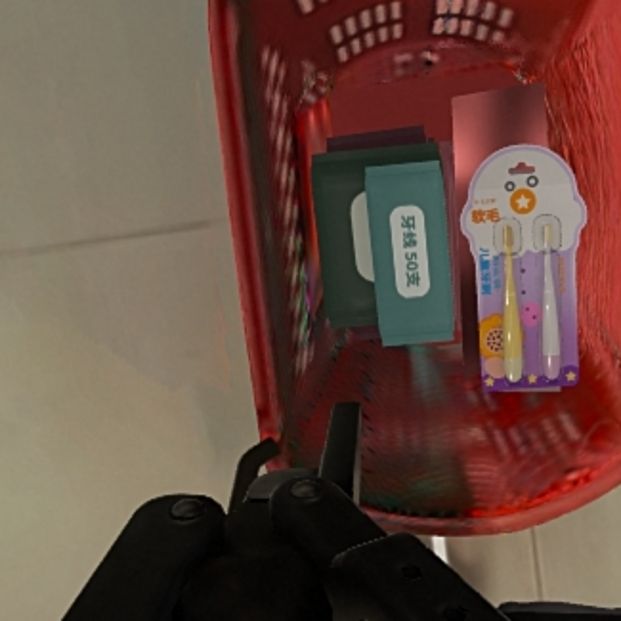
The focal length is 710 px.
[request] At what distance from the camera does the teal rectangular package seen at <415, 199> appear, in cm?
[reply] approx. 63.5cm
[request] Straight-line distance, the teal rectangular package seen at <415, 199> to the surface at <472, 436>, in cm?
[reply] approx. 23.0cm
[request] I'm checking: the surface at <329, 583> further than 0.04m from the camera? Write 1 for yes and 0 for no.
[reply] 1
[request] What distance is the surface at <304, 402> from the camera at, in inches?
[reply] approx. 25.2in
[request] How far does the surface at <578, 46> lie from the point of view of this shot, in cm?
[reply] approx. 59.8cm
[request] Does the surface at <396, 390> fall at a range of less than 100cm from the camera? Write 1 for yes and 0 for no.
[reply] 1
